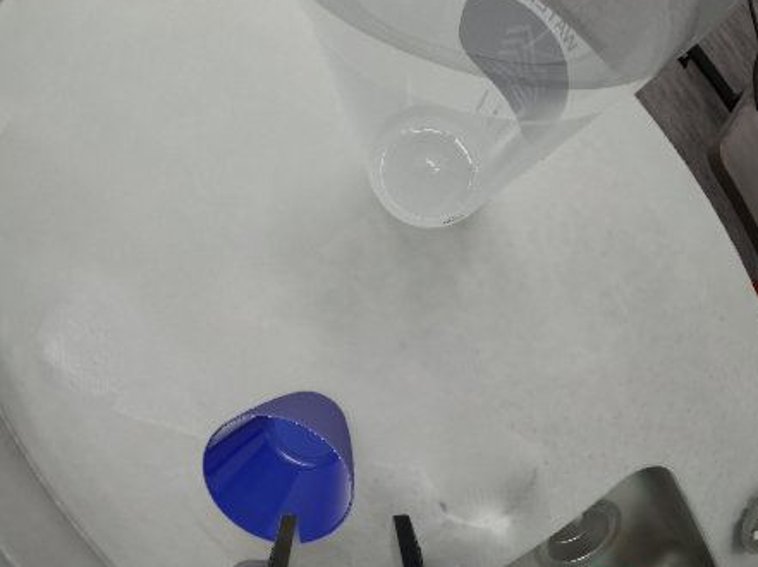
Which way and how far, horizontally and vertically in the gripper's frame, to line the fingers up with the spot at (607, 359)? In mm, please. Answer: 175 mm right, then 43 mm up
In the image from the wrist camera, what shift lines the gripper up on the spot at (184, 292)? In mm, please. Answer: 111 mm left, then 87 mm up
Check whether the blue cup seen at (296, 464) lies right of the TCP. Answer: no
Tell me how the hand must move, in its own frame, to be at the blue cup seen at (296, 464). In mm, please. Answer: 32 mm left, then 24 mm down, then 103 mm forward
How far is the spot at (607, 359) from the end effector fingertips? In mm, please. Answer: roughly 199 mm
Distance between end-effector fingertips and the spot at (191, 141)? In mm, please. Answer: roughly 257 mm
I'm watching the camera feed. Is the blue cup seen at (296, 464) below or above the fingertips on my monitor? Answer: above
